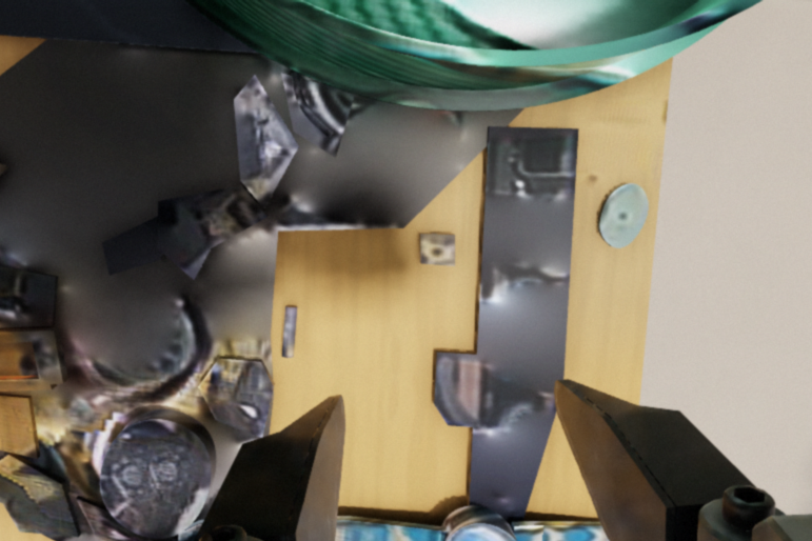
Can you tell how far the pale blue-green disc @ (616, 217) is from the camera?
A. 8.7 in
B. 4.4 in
A.
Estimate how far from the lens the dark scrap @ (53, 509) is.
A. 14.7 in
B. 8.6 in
B.
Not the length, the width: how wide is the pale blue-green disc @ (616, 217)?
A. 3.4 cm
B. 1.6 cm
B.
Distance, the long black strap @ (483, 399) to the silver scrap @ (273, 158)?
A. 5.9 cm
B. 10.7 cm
B.
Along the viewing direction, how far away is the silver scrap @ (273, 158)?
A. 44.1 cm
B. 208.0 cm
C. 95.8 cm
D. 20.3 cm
D.
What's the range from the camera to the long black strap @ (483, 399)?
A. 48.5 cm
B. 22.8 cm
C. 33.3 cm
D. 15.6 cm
B.
